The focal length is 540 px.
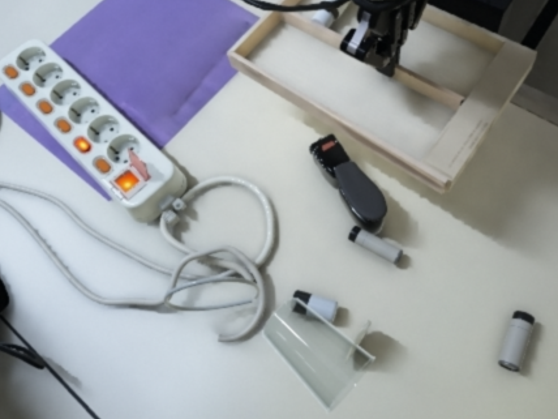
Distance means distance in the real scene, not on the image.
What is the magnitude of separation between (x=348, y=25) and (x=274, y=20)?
0.088 meters

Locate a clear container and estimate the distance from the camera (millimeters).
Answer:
[309, 328], 522 millimeters

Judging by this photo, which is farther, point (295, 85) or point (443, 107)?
point (295, 85)

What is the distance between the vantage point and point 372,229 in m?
0.597

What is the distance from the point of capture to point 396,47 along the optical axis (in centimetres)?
54.6

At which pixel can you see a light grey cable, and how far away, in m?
[11,186], 0.700 m

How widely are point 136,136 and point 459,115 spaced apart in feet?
1.232

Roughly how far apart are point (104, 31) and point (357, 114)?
0.431m

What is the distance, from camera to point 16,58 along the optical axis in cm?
74.0

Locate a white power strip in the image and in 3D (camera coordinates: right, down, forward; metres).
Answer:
(52, 86), at (-0.289, -0.158, 0.712)

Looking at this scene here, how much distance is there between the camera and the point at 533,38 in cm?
135.5

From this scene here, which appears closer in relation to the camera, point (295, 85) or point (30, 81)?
point (295, 85)

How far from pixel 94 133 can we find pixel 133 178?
0.096m

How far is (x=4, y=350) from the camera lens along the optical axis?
1.784 feet

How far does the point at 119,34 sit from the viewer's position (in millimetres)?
788

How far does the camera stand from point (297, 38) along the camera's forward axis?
627 millimetres

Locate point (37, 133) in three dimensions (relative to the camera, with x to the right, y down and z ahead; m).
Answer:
(-0.318, -0.100, 0.736)

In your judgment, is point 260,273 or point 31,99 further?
point 31,99

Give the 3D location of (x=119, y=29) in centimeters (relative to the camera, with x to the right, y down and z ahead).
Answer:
(-23.0, -26.1, 79.2)

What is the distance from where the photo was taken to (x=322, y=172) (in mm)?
642
